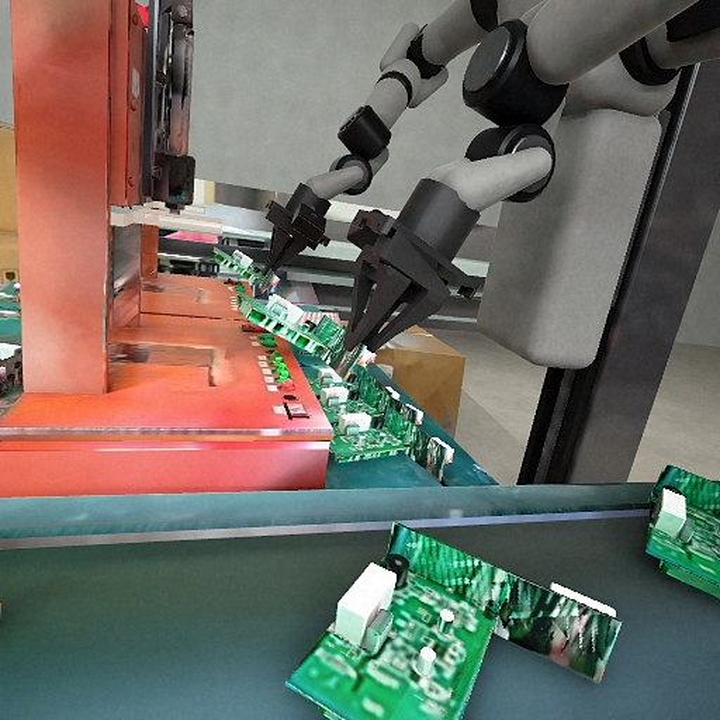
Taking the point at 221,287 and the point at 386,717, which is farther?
the point at 221,287

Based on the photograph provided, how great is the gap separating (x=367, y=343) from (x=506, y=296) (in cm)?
29.7

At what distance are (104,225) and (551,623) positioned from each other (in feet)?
1.079

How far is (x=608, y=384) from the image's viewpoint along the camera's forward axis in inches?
25.34

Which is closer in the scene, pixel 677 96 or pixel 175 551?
pixel 175 551

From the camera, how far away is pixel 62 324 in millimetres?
319

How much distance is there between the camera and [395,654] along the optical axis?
0.190m

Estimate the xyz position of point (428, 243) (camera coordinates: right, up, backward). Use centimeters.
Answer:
(5.2, 8.8, -37.0)

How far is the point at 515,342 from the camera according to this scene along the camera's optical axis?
60.5 centimetres

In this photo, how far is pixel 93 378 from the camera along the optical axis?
13.16 inches

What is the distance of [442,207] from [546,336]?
10.40 inches

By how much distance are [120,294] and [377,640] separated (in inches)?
16.78

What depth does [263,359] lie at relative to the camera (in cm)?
46.6

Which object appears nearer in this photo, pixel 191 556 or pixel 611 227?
pixel 191 556

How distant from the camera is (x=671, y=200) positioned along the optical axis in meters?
0.580

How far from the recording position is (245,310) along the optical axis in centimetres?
41.0

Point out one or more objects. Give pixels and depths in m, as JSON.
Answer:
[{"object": "green circuit board", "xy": [335, 355], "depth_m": 0.419}]

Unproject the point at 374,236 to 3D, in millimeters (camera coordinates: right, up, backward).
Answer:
(14, 114, -456)
